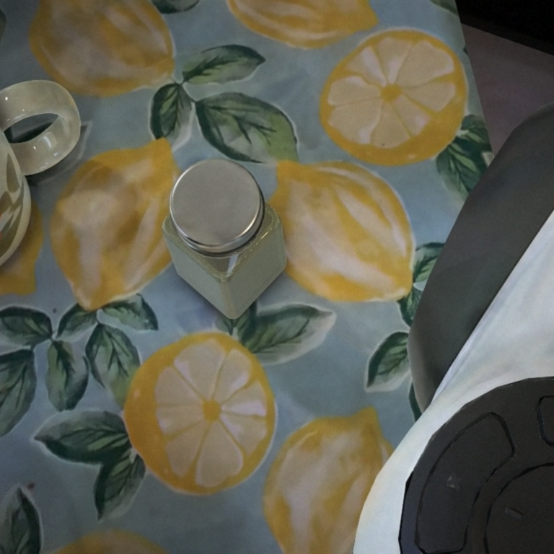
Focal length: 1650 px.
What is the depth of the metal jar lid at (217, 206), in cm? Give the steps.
Real size ≈ 4.3 cm
Opposite edges: (217, 158), (217, 254)
Apparent size = 254 - 158 = 96 px
Distance from the camera = focal length × real size / apparent size = 1650 × 4.3 / 96 = 73.9 cm
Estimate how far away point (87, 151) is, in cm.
85.6
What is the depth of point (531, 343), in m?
0.370
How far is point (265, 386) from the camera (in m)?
0.820
